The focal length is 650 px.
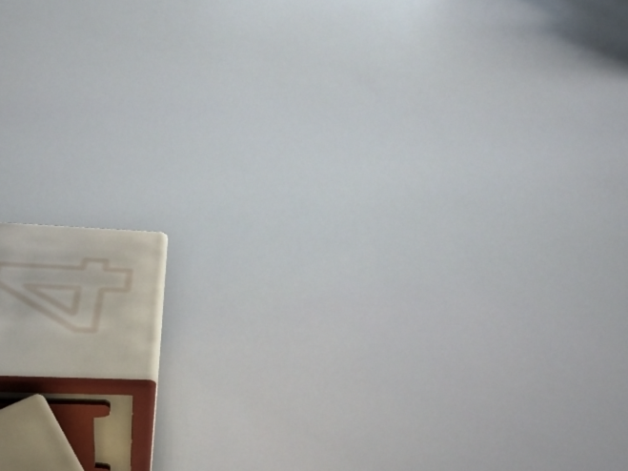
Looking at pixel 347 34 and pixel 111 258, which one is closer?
pixel 111 258

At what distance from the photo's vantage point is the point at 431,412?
0.13 meters

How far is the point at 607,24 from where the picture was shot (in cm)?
32.8

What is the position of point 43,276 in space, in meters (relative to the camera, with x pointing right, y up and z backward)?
(-0.040, -0.006, -0.094)

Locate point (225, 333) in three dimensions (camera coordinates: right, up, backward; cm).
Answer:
(-1.8, -2.0, -13.3)

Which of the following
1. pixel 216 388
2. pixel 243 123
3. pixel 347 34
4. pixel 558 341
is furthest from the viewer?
pixel 347 34

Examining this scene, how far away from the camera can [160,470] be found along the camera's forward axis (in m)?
0.11

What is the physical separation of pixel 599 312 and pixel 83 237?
0.398 ft

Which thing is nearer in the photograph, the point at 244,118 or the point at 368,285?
the point at 368,285

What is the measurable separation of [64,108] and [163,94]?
0.101ft

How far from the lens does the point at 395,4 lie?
298 millimetres

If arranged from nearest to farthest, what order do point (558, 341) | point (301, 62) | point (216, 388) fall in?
point (216, 388) → point (558, 341) → point (301, 62)

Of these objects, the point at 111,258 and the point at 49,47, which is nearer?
the point at 111,258

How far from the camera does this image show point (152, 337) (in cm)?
9.0

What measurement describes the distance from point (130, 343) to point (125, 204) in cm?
7.5

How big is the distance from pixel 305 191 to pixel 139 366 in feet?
0.32

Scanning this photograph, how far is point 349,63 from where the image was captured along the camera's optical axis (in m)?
0.24

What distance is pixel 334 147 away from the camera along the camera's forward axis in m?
0.20

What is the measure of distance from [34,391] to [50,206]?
0.256ft

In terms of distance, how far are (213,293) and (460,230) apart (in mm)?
71

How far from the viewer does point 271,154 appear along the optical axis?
18.5 centimetres

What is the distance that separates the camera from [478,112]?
22.9cm

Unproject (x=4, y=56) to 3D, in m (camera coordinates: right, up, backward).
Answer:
(-0.098, 0.057, -0.199)
